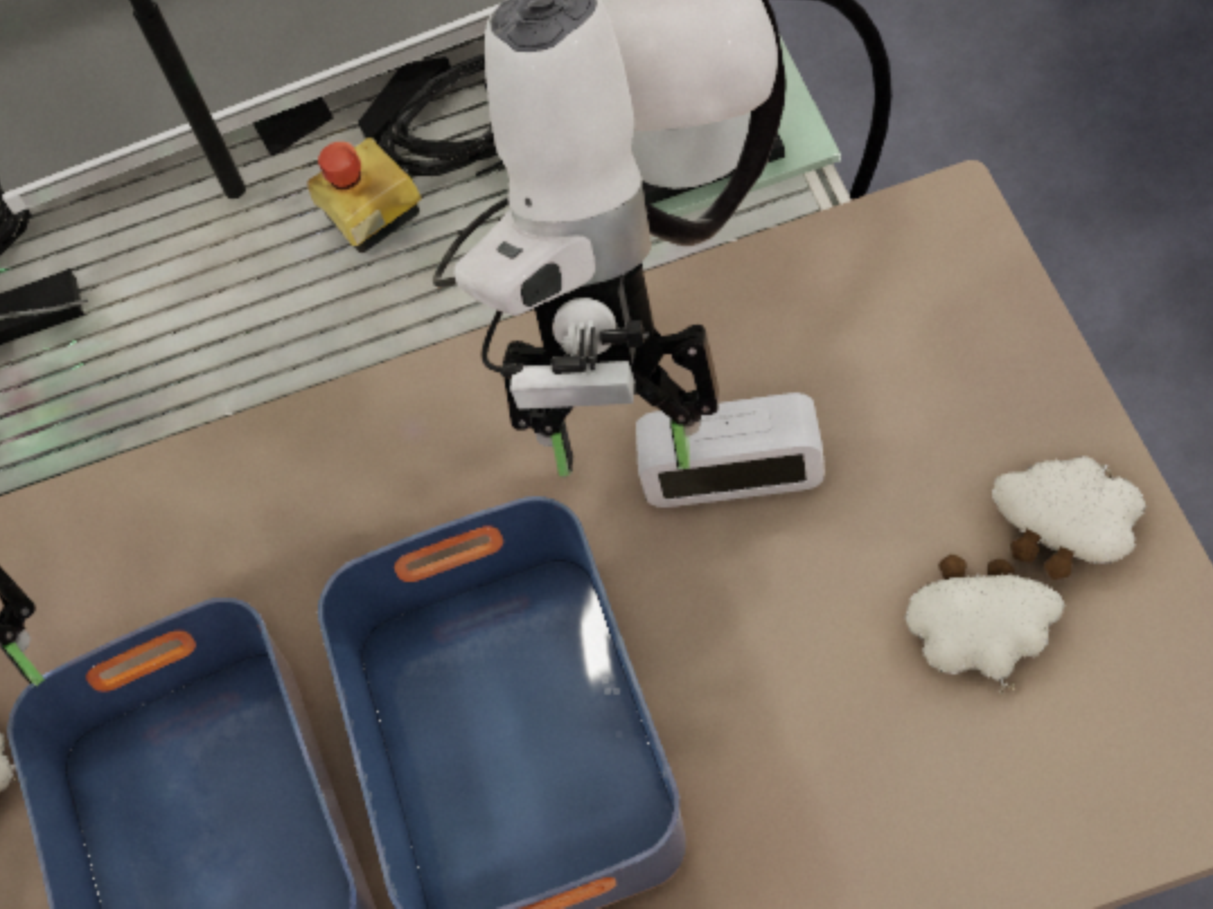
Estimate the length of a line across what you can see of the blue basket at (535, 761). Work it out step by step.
True size ~ 21.4 cm
Edges: (356, 770), (635, 677)
Size in the image = sqrt((635 - 356)**2 + (770 - 677)**2) = 294 px
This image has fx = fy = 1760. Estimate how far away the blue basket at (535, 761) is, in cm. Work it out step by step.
Distance = focal length * true size / size in the image = 1760 * 21.4 / 294 = 128.1 cm
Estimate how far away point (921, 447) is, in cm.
134.5
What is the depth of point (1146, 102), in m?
2.567
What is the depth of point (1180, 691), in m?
1.208
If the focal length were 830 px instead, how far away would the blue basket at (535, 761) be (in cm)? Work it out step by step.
Distance = focal length * true size / size in the image = 830 * 21.4 / 294 = 60.4 cm
